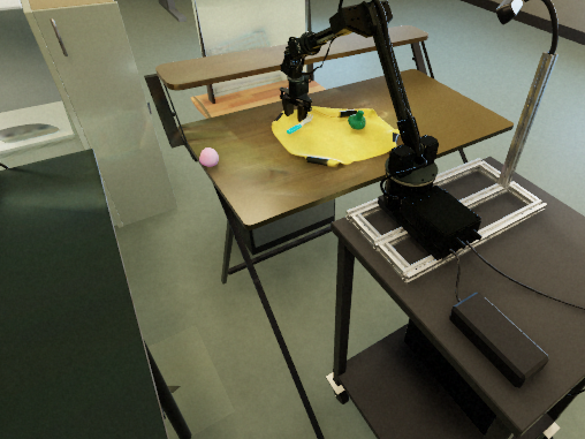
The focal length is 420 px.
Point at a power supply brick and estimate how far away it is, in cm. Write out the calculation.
Location: (487, 333)
Opposite edges: (482, 353), (512, 322)
Span in the image = √((512 − 482)² + (353 − 322)²) = 43 px
Physical span ≈ 6.6 cm
Distance = focal length × physical span / span in the image = 420 × 6.6 / 43 = 64.5 cm
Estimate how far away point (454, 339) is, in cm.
63.9
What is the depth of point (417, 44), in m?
1.414
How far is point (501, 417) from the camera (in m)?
0.567
